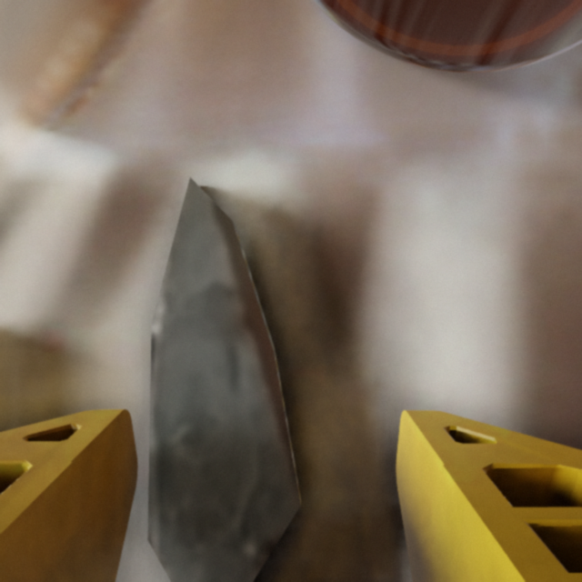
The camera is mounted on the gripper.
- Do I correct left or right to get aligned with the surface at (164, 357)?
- left
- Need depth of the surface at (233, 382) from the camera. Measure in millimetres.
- 97 millimeters
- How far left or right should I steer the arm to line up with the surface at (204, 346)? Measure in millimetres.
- 9 millimeters to the left
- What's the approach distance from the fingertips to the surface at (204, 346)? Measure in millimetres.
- 10 millimeters
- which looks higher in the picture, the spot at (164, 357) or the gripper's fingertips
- the spot at (164, 357)
